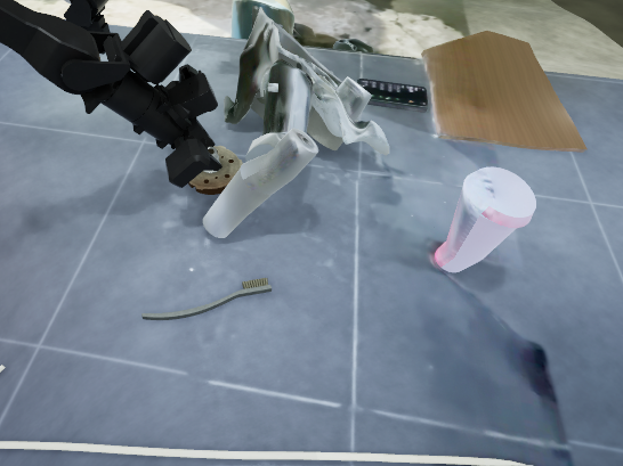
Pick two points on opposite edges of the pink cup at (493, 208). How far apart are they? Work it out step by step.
Real size ~ 13.4 cm
Edges: (471, 265), (509, 171)
Apparent size = sqrt((509 - 471)**2 + (265 - 171)**2) = 101 px
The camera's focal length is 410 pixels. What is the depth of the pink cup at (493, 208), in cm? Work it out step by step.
Depth = focal length * real size / apparent size = 410 * 13.4 / 101 = 54.4 cm
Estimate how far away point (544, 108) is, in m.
0.830
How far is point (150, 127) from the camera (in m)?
0.557
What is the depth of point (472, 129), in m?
0.785
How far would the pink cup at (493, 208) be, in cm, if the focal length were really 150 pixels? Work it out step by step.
Depth = focal length * real size / apparent size = 150 * 13.4 / 101 = 19.9 cm
